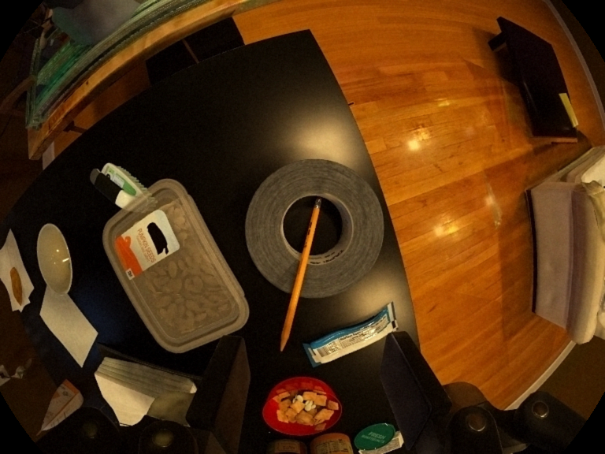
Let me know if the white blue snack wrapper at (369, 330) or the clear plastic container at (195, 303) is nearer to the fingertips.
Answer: the clear plastic container
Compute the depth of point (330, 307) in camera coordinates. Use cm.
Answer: around 31.4 centimeters
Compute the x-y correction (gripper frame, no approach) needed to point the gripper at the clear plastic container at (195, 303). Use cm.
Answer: left by 12.4 centimeters / down by 6.8 centimeters
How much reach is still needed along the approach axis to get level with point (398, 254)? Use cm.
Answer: around 23.4 centimeters
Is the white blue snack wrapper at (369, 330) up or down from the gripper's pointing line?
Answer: down
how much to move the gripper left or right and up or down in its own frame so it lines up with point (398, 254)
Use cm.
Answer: right by 12.9 centimeters / down by 3.8 centimeters
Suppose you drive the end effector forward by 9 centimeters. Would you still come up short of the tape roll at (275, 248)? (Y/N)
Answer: Y
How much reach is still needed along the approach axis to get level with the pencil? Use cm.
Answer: around 16.7 centimeters
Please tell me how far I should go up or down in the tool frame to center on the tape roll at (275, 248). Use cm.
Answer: down by 1.1 centimeters
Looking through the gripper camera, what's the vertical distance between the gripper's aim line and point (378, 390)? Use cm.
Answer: down by 28.6 centimeters
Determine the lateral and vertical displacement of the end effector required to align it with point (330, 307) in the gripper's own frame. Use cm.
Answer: right by 3.4 centimeters / down by 10.8 centimeters
